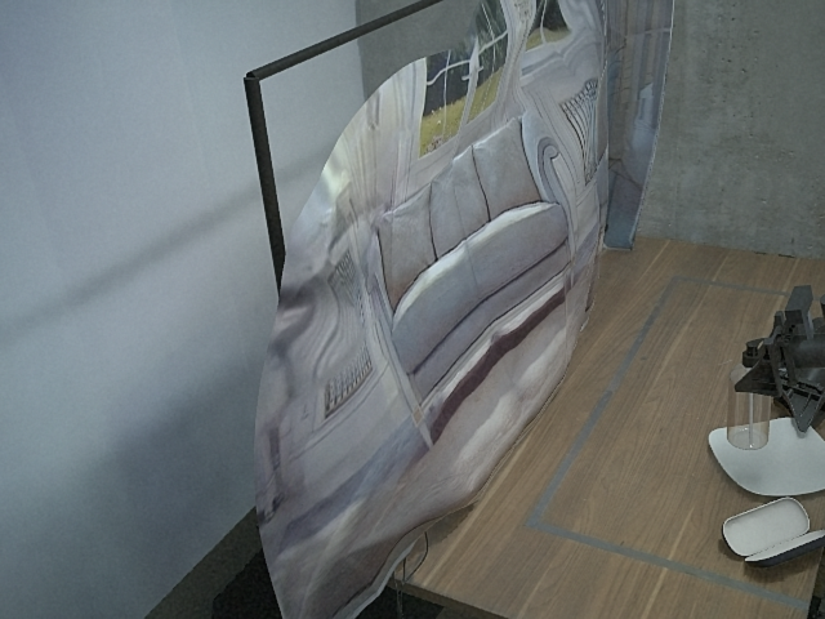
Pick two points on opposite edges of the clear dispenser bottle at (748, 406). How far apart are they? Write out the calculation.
Real span ≈ 6.7 cm
Edge pixels: (728, 406), (770, 406)
Span in pixels = 770 - 728 = 42 px
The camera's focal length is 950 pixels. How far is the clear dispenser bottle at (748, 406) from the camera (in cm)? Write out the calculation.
Distance = focal length * real span / span in pixels = 950 * 6.7 / 42 = 151.5 cm
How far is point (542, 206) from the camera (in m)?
1.88
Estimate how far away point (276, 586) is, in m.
1.28
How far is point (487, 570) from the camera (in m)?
1.59
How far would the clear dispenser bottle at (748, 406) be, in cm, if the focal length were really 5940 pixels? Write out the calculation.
Distance = focal length * real span / span in pixels = 5940 * 6.7 / 42 = 947.6 cm
